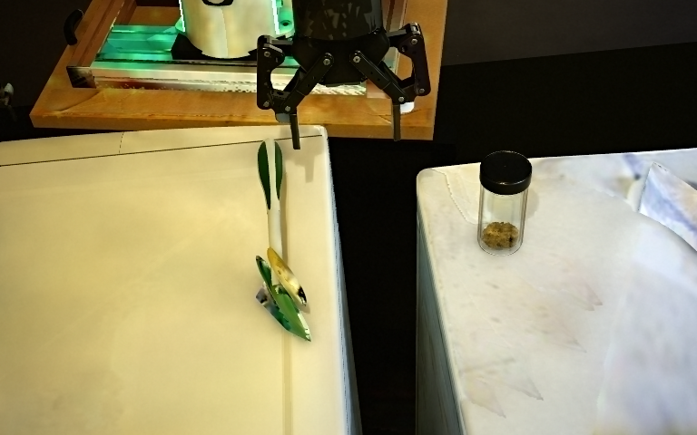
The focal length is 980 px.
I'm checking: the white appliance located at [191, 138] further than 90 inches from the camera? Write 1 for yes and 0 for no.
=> 0
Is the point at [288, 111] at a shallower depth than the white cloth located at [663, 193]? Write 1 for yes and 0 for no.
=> 1
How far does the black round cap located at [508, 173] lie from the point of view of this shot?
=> Approximately 36.9 inches.
